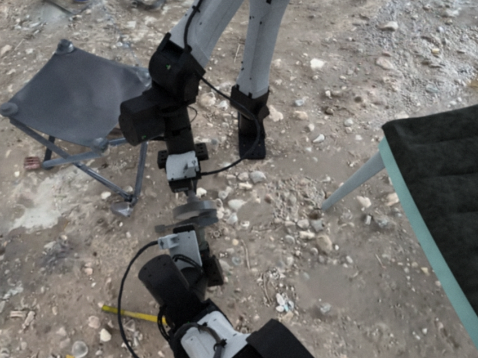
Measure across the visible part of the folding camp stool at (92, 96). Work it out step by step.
Real size ≈ 27.8 cm
Edge pixels: (65, 163), (108, 59)
Size in pixels = √((108 - 65)² + (163 - 59)²) = 113 px
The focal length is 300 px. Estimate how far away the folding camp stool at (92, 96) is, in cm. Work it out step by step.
Distance from the camera = focal length · real size / size in pixels = 300 · 27.8 / 113 = 73.8 cm
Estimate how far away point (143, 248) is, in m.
0.55
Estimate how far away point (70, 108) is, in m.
0.68
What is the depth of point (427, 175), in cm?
38.6
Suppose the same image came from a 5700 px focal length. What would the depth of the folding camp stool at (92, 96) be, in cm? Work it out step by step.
Distance from the camera = focal length · real size / size in pixels = 5700 · 27.8 / 113 = 1402.3 cm
